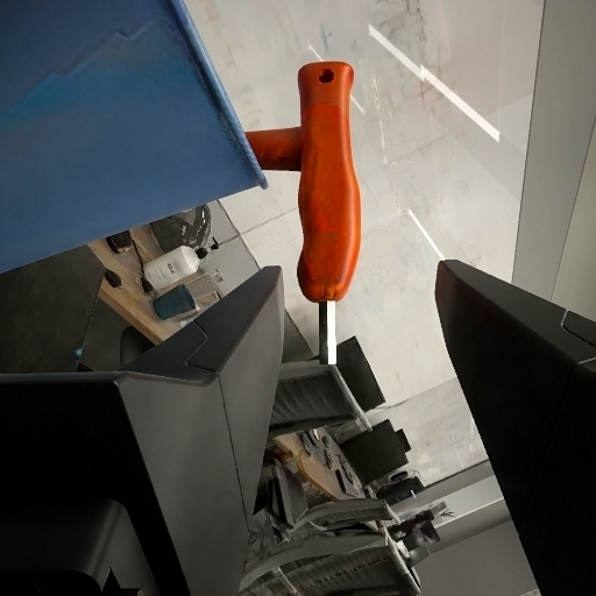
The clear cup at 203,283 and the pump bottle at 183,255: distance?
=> 0.28 metres
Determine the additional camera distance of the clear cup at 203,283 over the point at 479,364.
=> 1.31 metres
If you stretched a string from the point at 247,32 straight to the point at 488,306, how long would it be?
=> 1.36 metres
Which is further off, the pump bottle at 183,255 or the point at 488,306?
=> the pump bottle at 183,255
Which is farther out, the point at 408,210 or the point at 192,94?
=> the point at 408,210
